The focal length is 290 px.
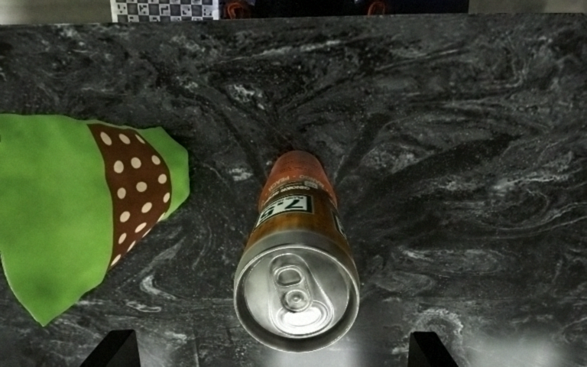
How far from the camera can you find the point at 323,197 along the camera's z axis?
0.184 meters

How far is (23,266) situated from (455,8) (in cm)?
71.4

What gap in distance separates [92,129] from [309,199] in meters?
0.203

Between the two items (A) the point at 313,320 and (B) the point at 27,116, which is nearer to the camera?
(A) the point at 313,320

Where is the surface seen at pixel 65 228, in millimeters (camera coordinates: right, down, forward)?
(-170, 33, 213)

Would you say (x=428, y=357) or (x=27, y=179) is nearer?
(x=428, y=357)

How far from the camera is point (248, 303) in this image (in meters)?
0.129

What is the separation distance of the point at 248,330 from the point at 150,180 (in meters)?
0.222

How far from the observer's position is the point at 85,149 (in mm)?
229

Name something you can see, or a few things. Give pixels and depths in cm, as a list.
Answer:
- green snack bag (91, 173): 23.2 cm

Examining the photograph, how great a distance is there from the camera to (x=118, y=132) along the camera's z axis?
0.911ft

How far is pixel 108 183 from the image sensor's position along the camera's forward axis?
0.810 ft

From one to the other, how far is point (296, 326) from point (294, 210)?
5.4 centimetres

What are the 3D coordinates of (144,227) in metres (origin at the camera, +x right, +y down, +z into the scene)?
(-0.157, 0.046, 0.301)

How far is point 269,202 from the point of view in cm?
18.2

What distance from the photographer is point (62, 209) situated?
0.212 meters

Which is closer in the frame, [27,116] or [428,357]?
[428,357]

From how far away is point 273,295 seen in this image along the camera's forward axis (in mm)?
126
